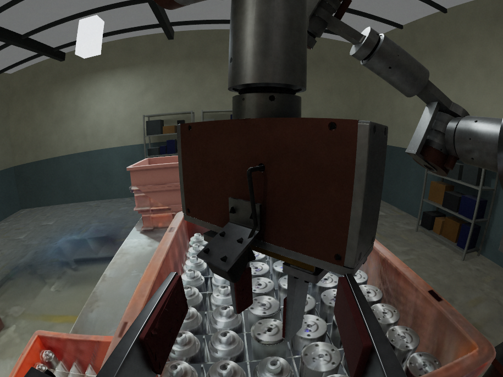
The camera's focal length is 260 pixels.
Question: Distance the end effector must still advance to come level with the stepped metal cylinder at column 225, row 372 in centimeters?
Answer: about 4.1 cm

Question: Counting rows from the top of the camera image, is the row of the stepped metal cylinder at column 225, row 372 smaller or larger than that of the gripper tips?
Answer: larger

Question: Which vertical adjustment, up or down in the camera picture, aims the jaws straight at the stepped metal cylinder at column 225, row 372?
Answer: down

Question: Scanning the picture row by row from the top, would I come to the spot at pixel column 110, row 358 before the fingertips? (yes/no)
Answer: no

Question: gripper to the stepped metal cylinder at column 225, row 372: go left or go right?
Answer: left

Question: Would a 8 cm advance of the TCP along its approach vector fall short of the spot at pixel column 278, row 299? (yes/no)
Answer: yes

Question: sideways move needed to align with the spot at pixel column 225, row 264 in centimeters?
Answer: left by 2.2 cm

